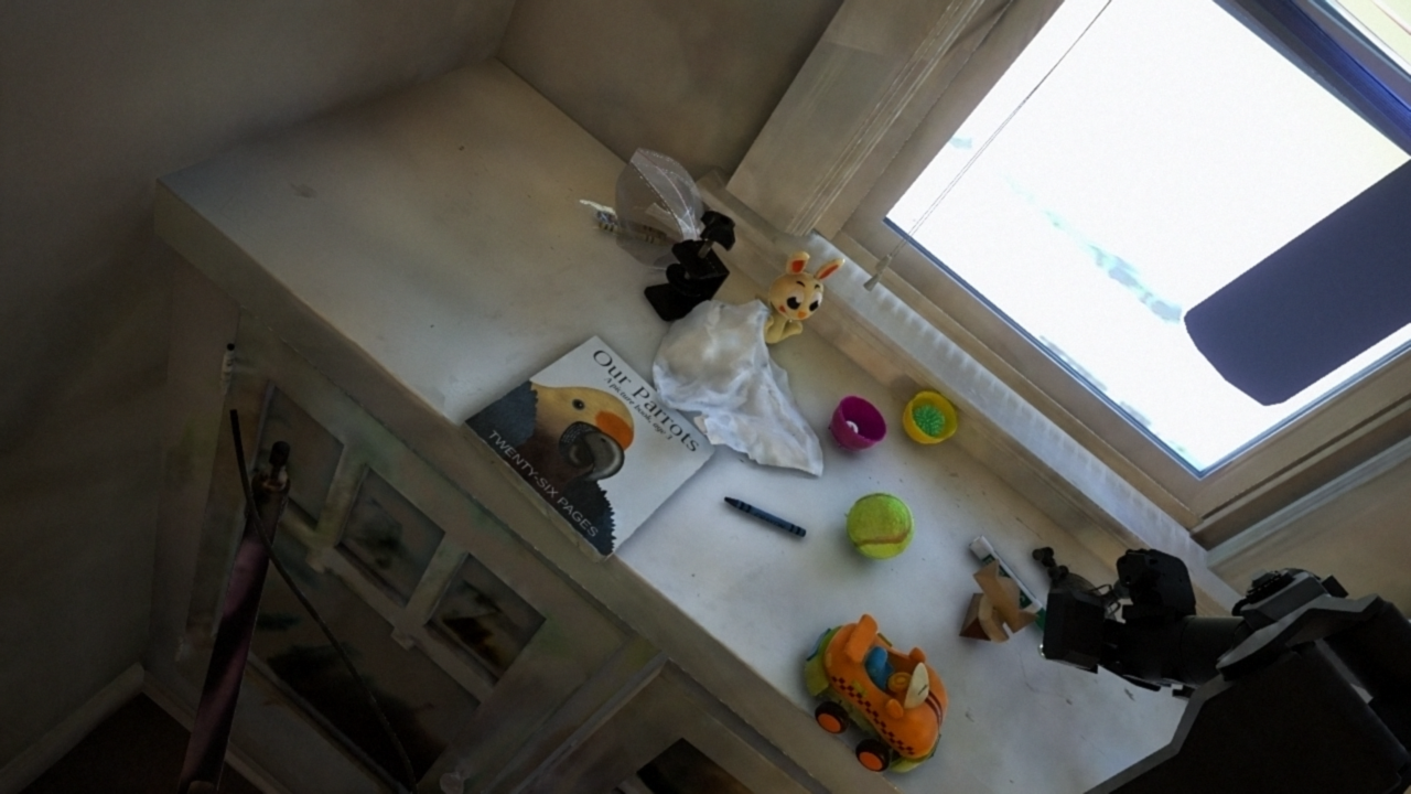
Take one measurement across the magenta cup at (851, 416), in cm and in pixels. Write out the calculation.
Physical size ≈ 5.7 cm
Opposite edges: (841, 400), (870, 447)
Apparent size = √((870 − 841)² + (447 − 400)²) = 55 px
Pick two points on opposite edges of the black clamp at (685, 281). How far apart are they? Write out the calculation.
Physical size ≈ 12.9 cm
Opposite edges: (661, 318), (729, 217)
Apparent size = √((729 − 661)² + (318 − 217)²) = 122 px
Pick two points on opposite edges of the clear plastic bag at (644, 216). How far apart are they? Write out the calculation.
Physical size ≈ 11.1 cm
Opposite edges: (616, 240), (692, 178)
Apparent size = √((692 − 616)² + (240 − 178)²) = 98 px
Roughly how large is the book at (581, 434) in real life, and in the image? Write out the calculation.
Physical size ≈ 15.9 cm
Opposite edges: (525, 381), (658, 508)
Apparent size = √((658 − 525)² + (508 − 381)²) = 184 px
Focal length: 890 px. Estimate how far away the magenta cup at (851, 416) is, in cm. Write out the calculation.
Distance = focal length × physical size ÷ apparent size = 890 × 5.7 ÷ 55 = 92.2 cm
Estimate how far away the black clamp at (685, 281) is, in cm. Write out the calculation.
Distance = focal length × physical size ÷ apparent size = 890 × 12.9 ÷ 122 = 94.1 cm
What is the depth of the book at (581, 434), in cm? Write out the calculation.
Distance = focal length × physical size ÷ apparent size = 890 × 15.9 ÷ 184 = 76.9 cm
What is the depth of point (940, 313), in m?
1.034
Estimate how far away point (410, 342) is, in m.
0.760
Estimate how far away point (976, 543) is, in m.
0.934
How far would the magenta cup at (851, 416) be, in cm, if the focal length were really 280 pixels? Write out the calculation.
Distance = focal length × physical size ÷ apparent size = 280 × 5.7 ÷ 55 = 29.0 cm
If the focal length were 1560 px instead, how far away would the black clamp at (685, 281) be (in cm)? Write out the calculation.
Distance = focal length × physical size ÷ apparent size = 1560 × 12.9 ÷ 122 = 165.0 cm
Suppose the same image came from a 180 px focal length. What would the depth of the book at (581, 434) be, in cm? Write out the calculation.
Distance = focal length × physical size ÷ apparent size = 180 × 15.9 ÷ 184 = 15.6 cm
